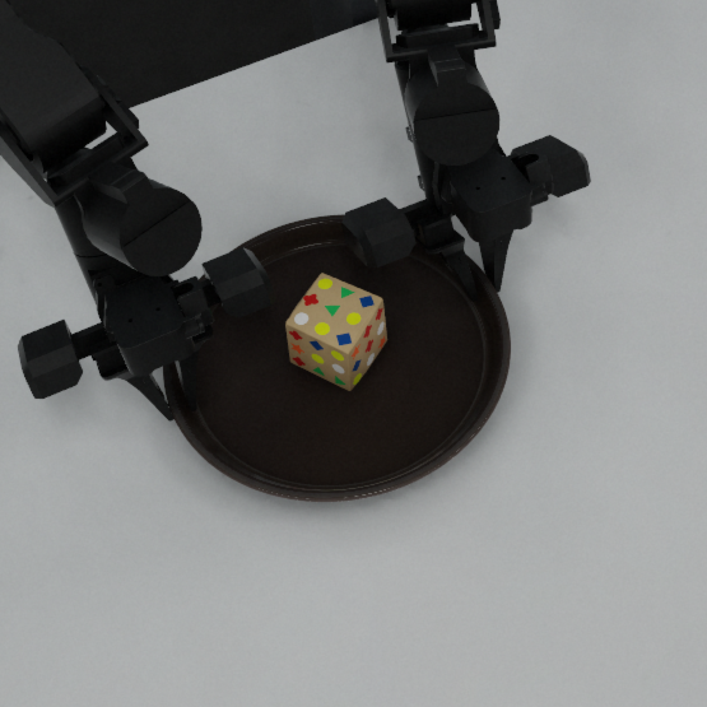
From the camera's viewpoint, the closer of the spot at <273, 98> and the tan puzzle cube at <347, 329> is the tan puzzle cube at <347, 329>.
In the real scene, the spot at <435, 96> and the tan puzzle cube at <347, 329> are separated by 200 mm, point to point.
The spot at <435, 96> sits 794 mm from the camera.
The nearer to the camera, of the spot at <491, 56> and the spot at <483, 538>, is the spot at <483, 538>.
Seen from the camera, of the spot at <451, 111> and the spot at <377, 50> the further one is the spot at <377, 50>.
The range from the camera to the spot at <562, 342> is 978 mm.
